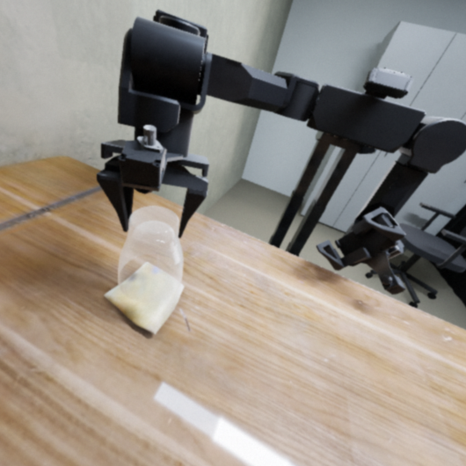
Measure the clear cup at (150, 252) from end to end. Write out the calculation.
Physical size ≈ 12.6 cm
Opposite edges: (150, 205), (150, 302)
Size in pixels = 302 - 205 = 97 px
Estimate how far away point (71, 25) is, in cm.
54.5
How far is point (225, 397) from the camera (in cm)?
25.2
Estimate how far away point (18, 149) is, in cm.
54.1
